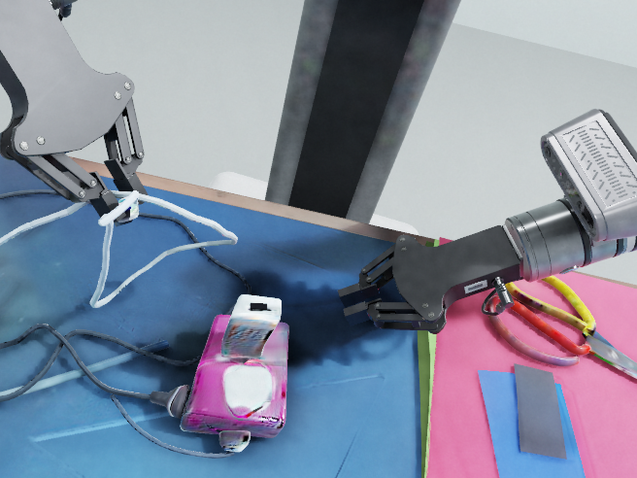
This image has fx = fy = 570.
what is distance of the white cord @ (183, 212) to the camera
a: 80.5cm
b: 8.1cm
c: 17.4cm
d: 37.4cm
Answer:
d
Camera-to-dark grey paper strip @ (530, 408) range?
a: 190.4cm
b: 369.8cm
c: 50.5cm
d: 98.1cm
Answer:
c
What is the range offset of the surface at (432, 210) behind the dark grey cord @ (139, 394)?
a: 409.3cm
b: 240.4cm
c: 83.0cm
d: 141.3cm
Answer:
d
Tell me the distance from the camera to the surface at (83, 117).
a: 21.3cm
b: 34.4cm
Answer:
b
